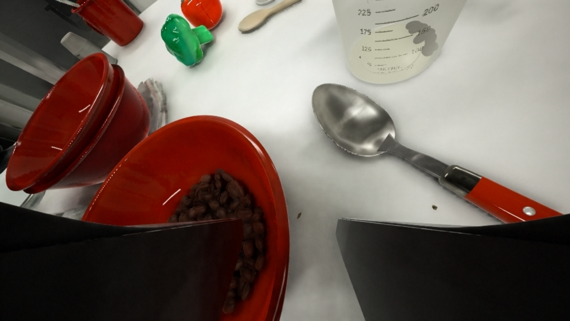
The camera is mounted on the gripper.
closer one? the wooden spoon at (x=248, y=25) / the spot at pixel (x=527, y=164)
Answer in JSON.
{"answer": "spot at pixel (x=527, y=164)"}
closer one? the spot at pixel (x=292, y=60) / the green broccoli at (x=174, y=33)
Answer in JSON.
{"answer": "spot at pixel (x=292, y=60)"}
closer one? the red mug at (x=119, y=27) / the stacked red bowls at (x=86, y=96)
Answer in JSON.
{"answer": "stacked red bowls"}
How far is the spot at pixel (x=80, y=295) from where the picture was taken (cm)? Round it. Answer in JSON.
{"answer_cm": 2}
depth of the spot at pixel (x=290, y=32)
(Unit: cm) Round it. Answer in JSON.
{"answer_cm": 21}
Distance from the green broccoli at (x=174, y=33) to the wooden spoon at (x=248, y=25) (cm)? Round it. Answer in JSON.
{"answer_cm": 9}
